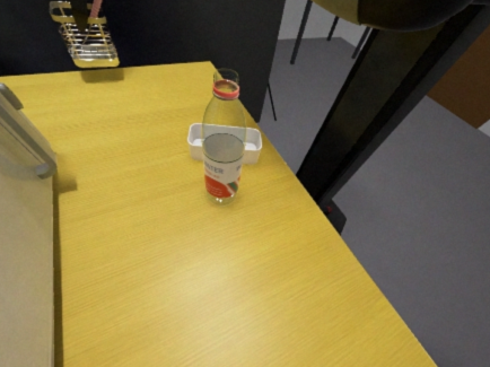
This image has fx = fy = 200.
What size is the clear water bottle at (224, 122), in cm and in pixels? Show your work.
Actual span ≈ 21.8 cm
Edges: (224, 68), (224, 206)
Apparent span = 206 − 68 = 138 px
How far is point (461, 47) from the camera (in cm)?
34.2
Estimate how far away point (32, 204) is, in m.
0.278
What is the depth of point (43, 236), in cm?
27.9
